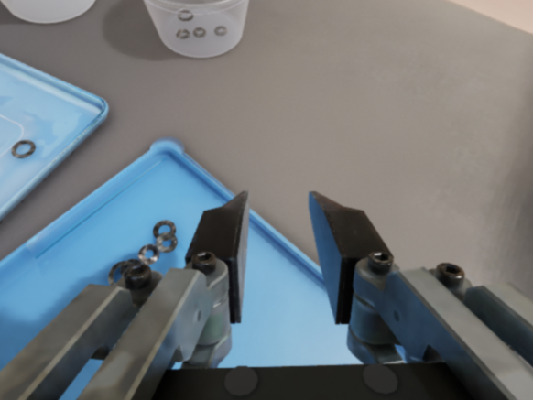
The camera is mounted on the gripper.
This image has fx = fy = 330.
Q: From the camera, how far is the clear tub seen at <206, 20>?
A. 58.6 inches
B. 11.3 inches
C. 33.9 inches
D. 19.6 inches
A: B
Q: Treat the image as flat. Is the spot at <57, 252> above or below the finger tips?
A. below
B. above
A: A
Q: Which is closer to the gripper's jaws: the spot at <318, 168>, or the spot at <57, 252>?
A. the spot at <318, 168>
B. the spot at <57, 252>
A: A
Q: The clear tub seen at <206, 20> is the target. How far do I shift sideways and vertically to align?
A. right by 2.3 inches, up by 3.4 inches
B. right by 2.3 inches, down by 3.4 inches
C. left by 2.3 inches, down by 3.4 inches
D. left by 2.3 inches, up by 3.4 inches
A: D
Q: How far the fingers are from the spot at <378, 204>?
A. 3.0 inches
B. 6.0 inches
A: B
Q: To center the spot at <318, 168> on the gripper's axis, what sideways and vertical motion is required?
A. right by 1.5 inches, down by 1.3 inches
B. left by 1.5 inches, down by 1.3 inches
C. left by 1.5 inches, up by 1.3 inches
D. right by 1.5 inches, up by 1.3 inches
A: A
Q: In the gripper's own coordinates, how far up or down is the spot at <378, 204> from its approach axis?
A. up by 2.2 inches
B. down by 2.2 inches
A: B
